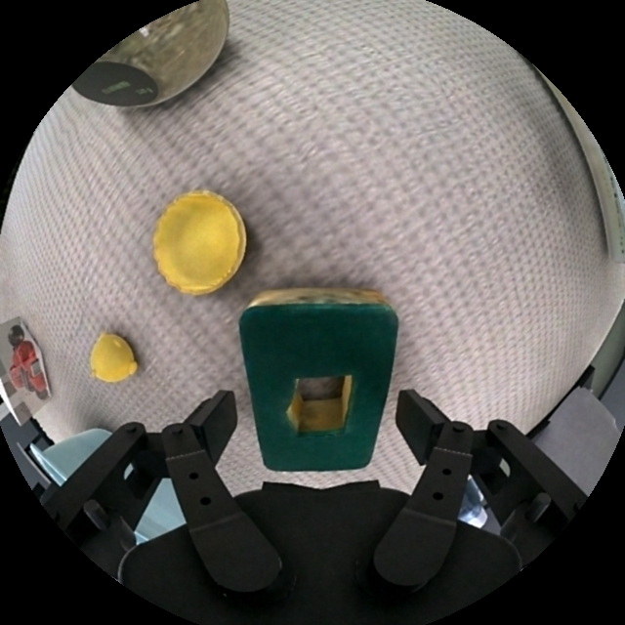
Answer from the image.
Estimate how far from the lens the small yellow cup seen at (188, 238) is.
about 10.5cm
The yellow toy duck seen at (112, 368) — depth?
about 10.5cm
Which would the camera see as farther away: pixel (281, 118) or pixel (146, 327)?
pixel (146, 327)
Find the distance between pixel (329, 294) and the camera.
about 10.3cm
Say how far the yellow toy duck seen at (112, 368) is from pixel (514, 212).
about 28.4cm
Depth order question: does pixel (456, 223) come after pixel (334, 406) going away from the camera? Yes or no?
no
